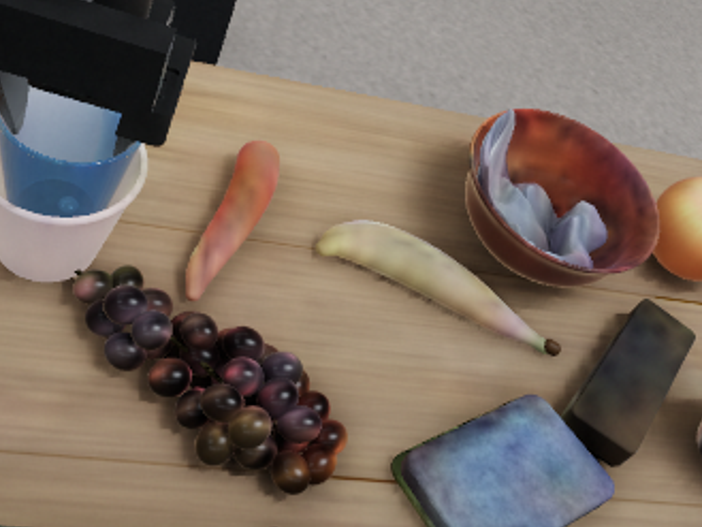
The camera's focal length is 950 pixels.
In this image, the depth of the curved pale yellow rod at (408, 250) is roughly twenty-five inches.
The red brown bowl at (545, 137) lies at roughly twenty-eight inches from the camera.
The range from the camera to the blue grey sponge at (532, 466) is twenty-three inches.
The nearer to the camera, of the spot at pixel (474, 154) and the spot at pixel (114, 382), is the spot at pixel (114, 382).
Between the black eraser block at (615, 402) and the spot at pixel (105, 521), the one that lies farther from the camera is the black eraser block at (615, 402).
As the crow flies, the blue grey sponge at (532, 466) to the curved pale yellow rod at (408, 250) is six inches.
